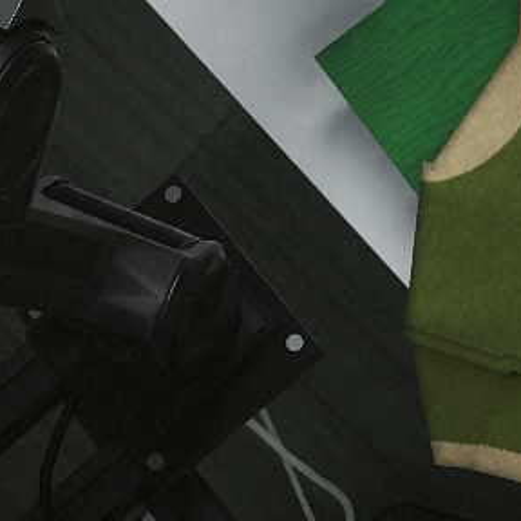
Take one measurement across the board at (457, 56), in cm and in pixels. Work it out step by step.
True size ~ 9.6 cm
Edges: (365, 126), (518, 11)
Size in the image = sqrt((518 - 365)**2 + (126 - 11)**2) = 191 px
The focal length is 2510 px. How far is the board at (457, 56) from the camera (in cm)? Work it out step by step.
Depth = focal length * true size / size in the image = 2510 * 9.6 / 191 = 126.2 cm
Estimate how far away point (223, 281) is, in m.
1.178
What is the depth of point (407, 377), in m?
2.075
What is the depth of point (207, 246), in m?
1.151
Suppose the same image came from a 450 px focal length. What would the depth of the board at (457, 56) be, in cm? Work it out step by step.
Depth = focal length * true size / size in the image = 450 * 9.6 / 191 = 22.6 cm
